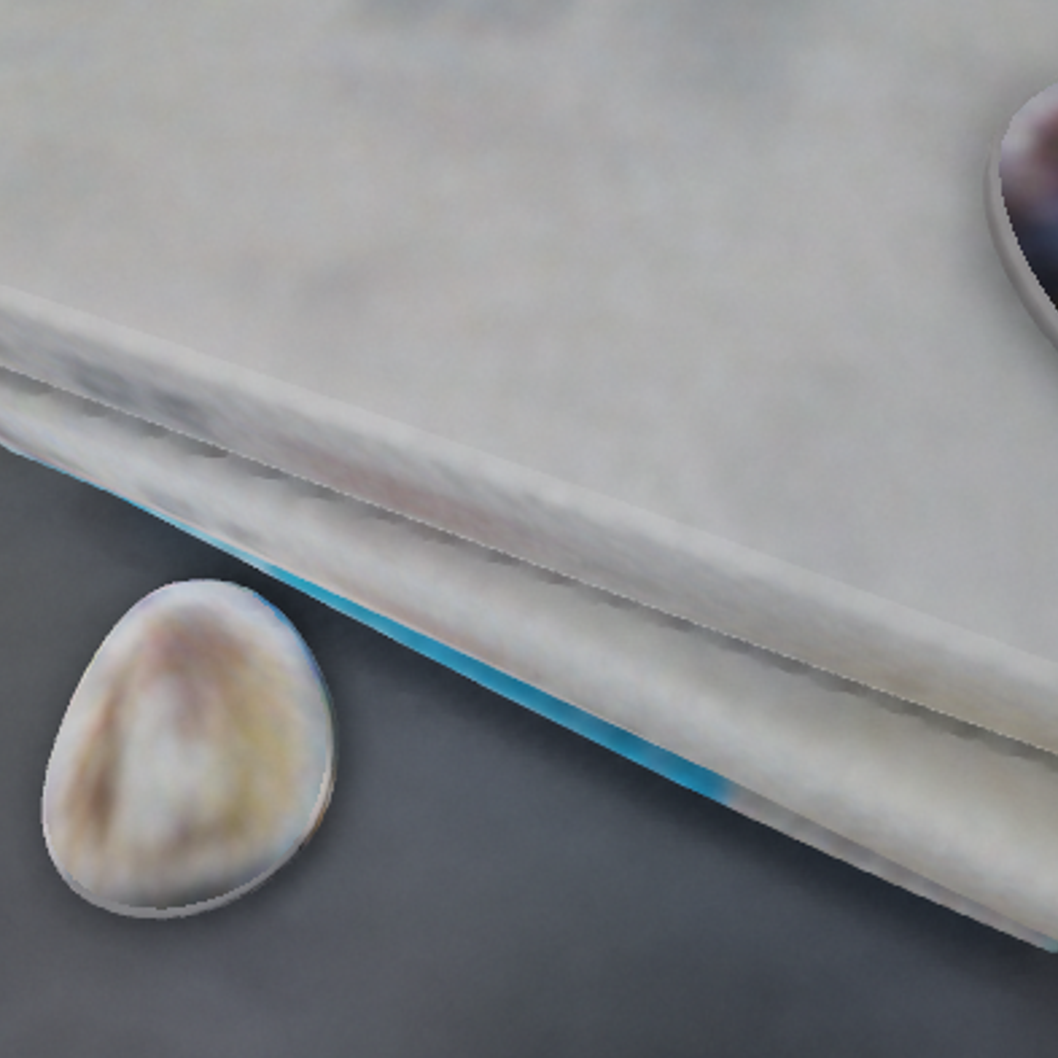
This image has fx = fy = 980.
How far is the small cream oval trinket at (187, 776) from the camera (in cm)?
18.2
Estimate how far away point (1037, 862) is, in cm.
14.1
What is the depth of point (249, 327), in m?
0.139
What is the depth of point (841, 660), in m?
0.141
